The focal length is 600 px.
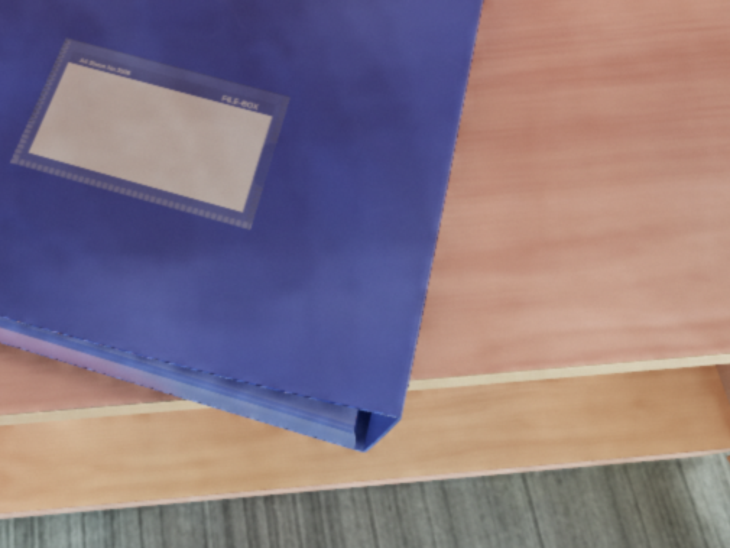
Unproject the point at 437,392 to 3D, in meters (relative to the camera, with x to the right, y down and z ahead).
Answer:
(0.064, 0.138, 0.720)

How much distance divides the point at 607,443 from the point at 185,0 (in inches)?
25.93

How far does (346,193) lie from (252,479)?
0.450 m

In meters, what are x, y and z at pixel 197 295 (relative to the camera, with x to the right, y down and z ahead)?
(-0.063, 0.008, 0.215)

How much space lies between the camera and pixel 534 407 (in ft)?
2.453

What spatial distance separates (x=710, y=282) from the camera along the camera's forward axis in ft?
1.098

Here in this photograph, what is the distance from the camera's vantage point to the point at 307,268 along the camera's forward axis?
0.234 m

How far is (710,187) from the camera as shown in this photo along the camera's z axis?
1.178 ft

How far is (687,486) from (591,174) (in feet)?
2.106

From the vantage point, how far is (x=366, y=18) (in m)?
0.295

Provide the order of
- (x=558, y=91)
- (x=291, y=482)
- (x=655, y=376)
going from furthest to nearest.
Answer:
(x=655, y=376)
(x=291, y=482)
(x=558, y=91)

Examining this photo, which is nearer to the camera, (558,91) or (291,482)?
(558,91)

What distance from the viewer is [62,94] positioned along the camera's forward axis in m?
0.233

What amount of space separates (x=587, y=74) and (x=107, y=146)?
0.817ft

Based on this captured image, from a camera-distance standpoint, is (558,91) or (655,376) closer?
(558,91)

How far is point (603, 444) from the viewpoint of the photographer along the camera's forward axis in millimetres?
752

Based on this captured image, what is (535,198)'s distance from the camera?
329 millimetres

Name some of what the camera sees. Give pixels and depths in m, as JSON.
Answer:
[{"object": "blue folder", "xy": [191, 135], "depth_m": 0.243}]
